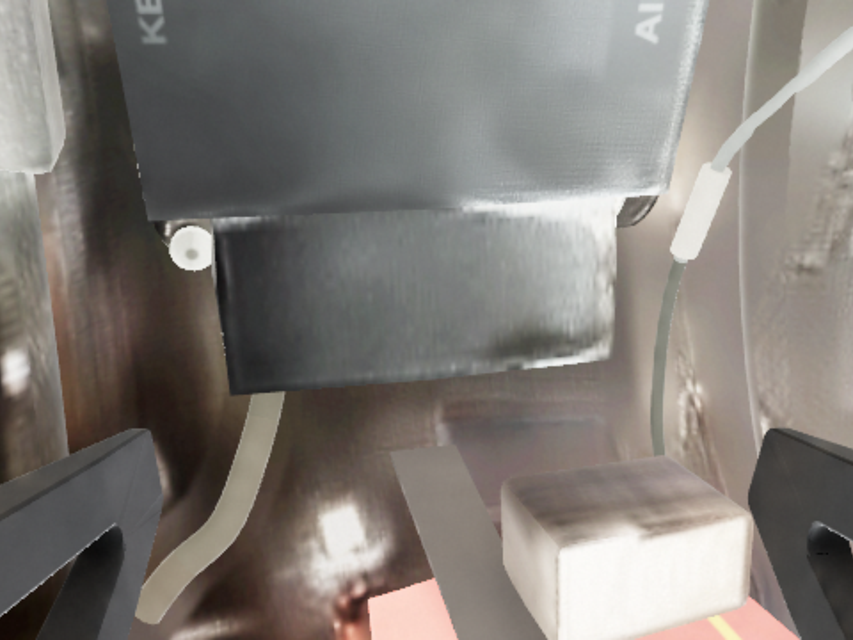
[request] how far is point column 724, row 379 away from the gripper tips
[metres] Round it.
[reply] 0.14 metres.
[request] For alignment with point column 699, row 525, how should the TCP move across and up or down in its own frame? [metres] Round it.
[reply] 0.06 metres to the right, then 0.04 metres down.
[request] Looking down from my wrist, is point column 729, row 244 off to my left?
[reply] Nope.
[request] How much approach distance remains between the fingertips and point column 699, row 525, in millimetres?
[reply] 30 millimetres.
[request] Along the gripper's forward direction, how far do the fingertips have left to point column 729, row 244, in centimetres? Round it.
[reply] 11 centimetres.
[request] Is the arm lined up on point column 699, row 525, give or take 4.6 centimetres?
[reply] Nope.
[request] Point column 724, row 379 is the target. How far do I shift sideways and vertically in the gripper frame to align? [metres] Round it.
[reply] 0.09 metres to the right, then 0.04 metres down.
